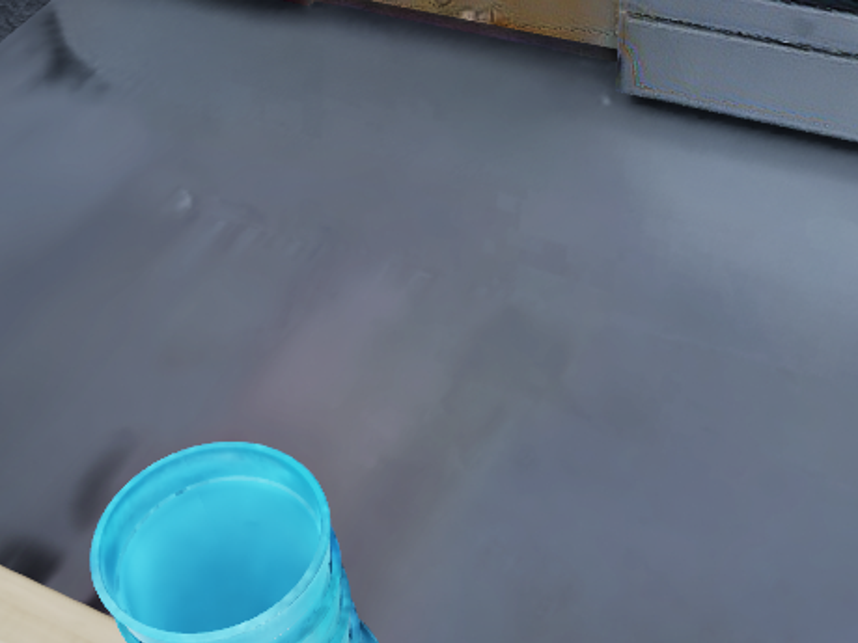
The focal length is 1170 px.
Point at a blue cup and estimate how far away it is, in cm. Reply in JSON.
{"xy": [221, 595], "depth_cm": 43.6}
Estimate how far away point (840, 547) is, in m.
1.850
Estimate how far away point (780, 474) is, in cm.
195.0
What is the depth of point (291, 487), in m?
0.387
